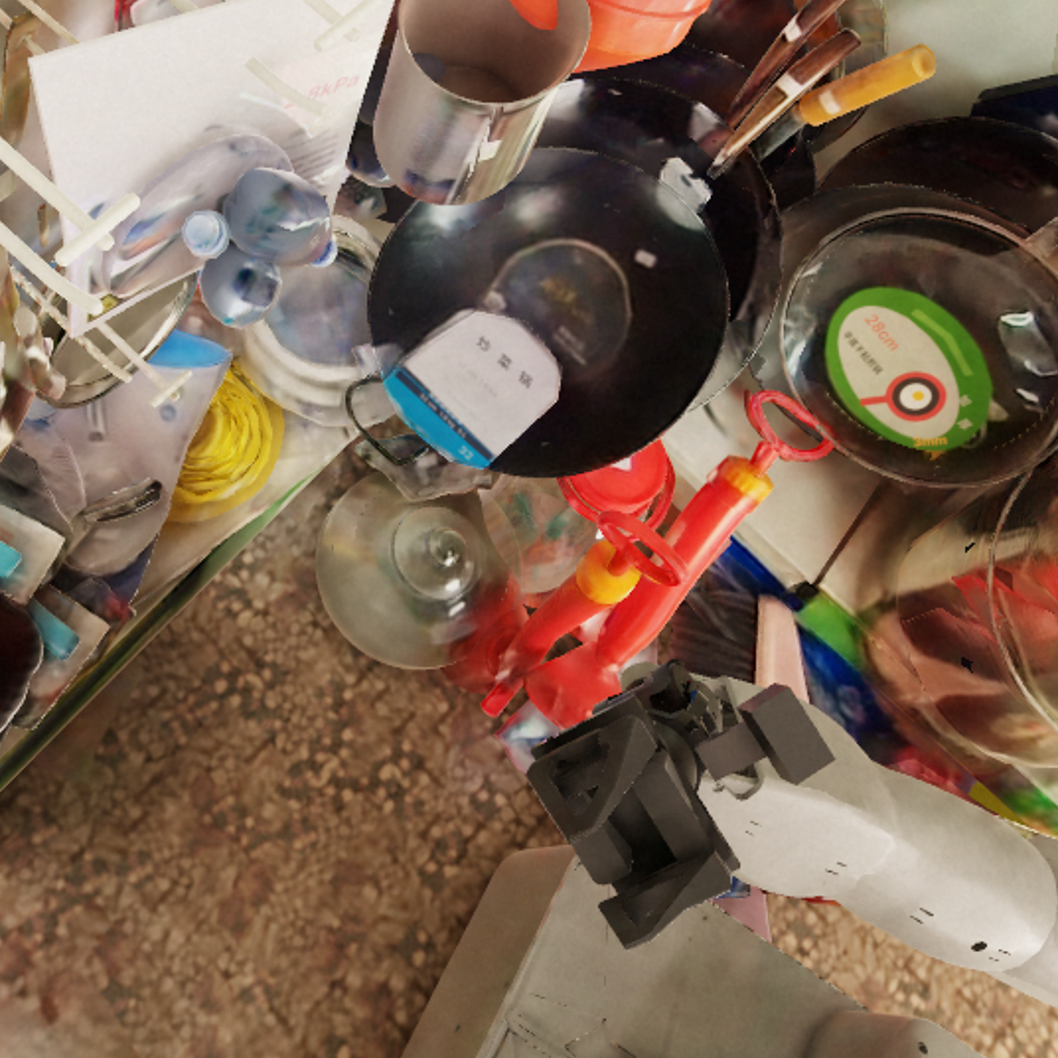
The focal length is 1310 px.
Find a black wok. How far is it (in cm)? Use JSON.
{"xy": [632, 283], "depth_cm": 130.5}
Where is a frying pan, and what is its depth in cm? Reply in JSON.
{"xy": [897, 330], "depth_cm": 125.1}
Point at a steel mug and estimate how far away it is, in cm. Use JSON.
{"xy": [462, 12], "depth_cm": 57.0}
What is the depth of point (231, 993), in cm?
129.9
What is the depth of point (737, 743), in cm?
68.2
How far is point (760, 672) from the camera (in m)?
1.444
